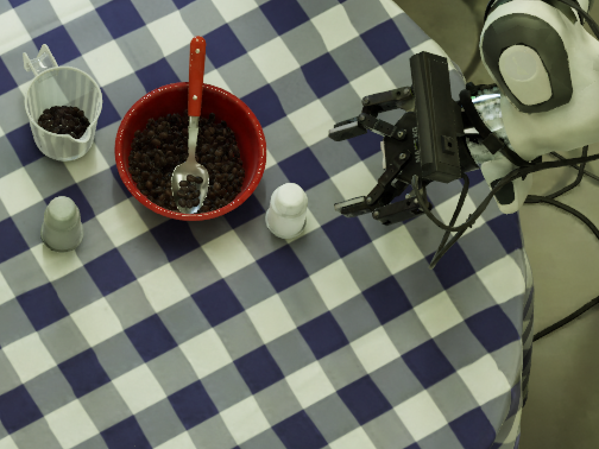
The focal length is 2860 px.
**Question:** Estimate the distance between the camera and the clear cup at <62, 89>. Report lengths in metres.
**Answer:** 3.10

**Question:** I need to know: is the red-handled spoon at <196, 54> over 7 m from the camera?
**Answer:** no

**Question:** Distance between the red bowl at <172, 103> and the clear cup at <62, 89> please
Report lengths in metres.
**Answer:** 0.12

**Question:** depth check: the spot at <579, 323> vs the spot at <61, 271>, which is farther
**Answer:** spot at <579, 323>

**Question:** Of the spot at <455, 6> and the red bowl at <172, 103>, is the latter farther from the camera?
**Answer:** no

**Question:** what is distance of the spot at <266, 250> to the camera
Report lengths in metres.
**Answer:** 3.09

